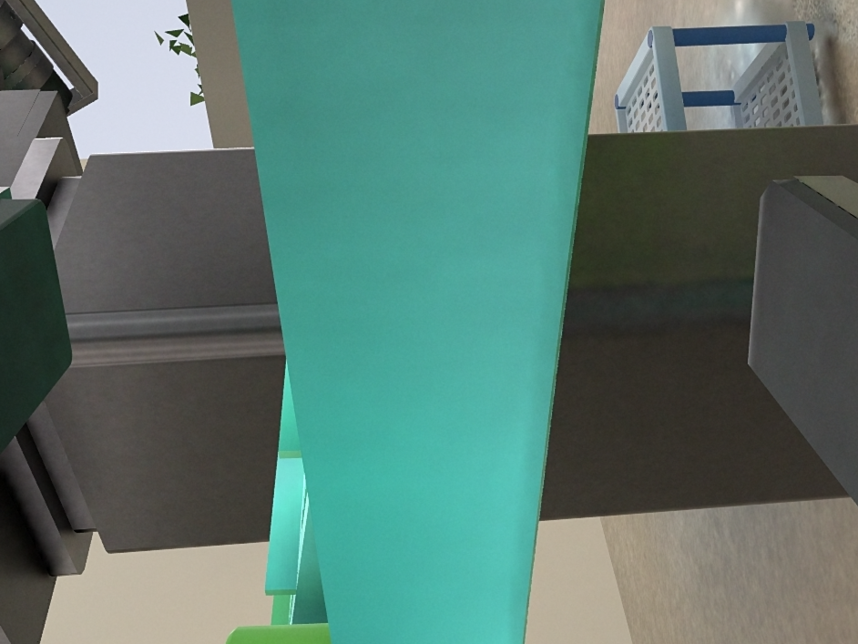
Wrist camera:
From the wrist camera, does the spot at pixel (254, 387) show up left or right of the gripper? left
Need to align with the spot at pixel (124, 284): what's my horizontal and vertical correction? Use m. left 0.13, then down 0.12
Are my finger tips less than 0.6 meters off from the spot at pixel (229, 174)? yes
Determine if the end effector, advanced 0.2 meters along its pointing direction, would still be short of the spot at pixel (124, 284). yes
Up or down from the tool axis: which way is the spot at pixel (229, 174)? down
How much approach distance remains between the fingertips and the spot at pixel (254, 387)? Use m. 0.30
